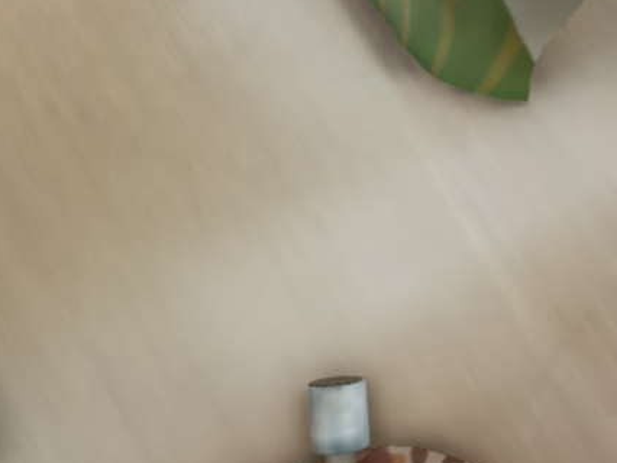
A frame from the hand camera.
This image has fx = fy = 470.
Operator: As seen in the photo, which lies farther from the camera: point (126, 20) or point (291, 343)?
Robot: Point (126, 20)
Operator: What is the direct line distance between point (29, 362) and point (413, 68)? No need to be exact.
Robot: 18 cm
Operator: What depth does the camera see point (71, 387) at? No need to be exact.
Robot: 18 cm
